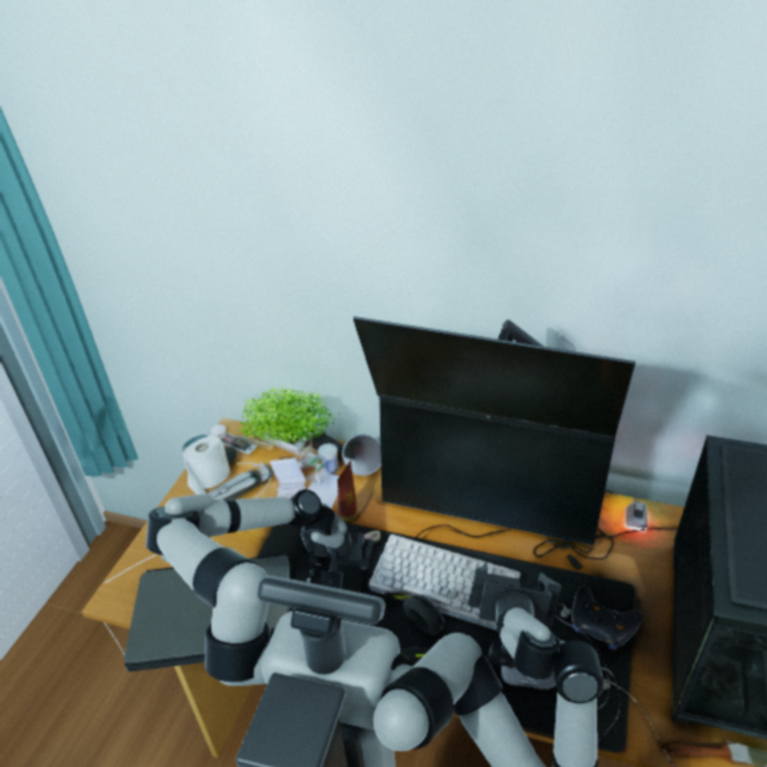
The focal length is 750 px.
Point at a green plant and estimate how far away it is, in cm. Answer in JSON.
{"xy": [286, 424], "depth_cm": 190.7}
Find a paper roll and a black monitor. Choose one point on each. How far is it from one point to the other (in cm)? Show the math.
Paper roll: pixel (209, 452), depth ≈ 192.2 cm
Black monitor: pixel (485, 467), depth ≈ 173.5 cm
Difference in the image plane ≈ 69.5 cm
Depth difference = 192.2 - 173.5 = 18.7 cm
Straight-line distance = √(difference in the image plane² + depth difference²) = √(69.5² + 18.7²) = 72.0 cm
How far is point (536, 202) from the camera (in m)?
1.573
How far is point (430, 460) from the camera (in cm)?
177.0
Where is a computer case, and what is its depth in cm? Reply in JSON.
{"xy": [742, 671], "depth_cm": 131.1}
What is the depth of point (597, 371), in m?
1.390
